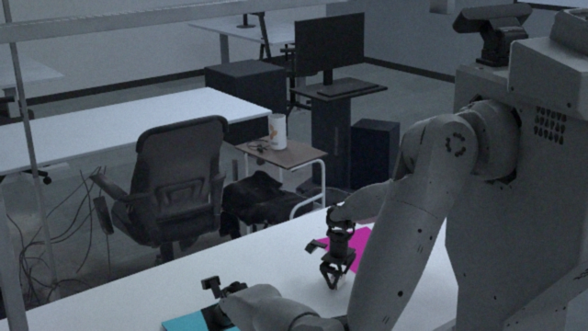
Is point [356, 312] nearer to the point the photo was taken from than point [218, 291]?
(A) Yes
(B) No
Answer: (A) Yes
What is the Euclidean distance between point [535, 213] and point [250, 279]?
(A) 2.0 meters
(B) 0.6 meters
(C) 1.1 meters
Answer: (C) 1.1 meters
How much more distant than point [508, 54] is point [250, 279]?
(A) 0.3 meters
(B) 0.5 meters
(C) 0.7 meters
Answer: (C) 0.7 meters
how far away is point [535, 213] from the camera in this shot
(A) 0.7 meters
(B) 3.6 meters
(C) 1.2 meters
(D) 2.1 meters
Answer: (C) 1.2 meters
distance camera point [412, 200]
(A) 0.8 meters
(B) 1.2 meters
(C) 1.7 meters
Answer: (B) 1.2 meters
